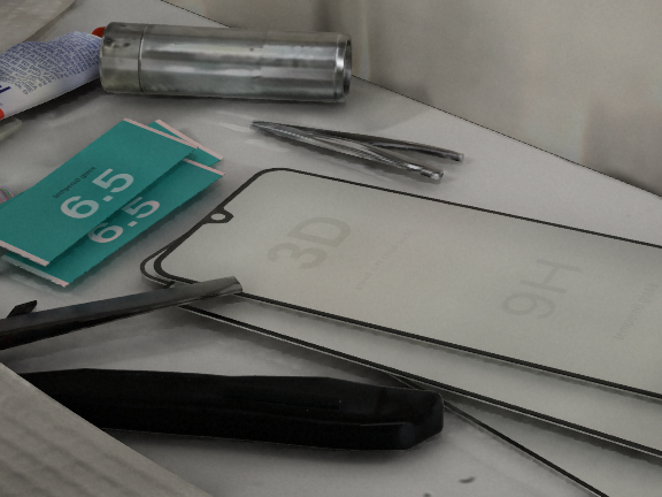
| the teal cards at pixel (x=84, y=182) depth | 519 mm |
| Euclidean distance the teal cards at pixel (x=84, y=182) to the silver metal tube at pixel (x=143, y=55) | 77 mm |
| camera-to-spot at (x=133, y=298) distance | 452 mm |
| depth at the silver metal tube at pixel (x=143, y=55) | 581 mm |
| farther from camera (the spot at (x=657, y=428) vs the spot at (x=479, y=69)) | the spot at (x=479, y=69) |
